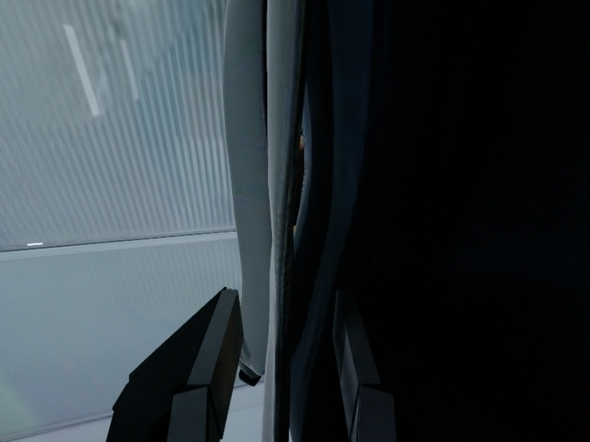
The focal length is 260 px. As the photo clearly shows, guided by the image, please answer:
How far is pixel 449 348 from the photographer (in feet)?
0.30

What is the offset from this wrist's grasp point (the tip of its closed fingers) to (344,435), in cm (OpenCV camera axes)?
(3.2, 8.9, 4.7)

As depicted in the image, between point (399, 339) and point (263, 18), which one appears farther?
point (263, 18)

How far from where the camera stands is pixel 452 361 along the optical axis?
92 mm

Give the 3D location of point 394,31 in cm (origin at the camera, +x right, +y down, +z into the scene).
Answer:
(3.5, -6.6, 8.9)

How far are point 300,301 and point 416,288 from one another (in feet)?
0.49

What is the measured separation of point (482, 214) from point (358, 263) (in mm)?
78

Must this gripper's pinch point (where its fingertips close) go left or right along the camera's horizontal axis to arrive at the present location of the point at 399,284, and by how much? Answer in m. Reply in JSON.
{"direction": "right", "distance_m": 0.050}

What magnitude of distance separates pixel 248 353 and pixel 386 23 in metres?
0.28

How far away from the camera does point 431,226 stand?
95mm

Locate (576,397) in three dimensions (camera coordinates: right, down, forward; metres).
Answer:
(0.067, 0.042, 0.061)

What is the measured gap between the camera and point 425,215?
0.314 feet

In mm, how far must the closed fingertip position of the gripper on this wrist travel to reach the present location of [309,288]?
120

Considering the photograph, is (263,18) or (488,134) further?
(263,18)

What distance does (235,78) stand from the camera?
0.535 ft

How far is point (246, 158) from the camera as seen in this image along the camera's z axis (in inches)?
6.95

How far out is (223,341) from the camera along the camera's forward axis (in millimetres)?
80

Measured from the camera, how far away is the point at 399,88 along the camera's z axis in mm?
92

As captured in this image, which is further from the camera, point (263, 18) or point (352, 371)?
point (263, 18)

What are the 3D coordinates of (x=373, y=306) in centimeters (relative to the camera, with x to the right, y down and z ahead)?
(4.0, 4.4, 13.1)

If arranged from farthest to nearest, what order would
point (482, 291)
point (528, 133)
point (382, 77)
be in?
point (382, 77)
point (482, 291)
point (528, 133)

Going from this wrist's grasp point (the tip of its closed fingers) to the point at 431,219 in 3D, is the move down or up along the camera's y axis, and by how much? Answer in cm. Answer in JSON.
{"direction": "up", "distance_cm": 3.9}

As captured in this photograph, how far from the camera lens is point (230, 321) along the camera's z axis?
88 millimetres

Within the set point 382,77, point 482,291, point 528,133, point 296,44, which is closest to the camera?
point 296,44

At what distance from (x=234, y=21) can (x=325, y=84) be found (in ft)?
0.21

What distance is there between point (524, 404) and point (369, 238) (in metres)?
0.08
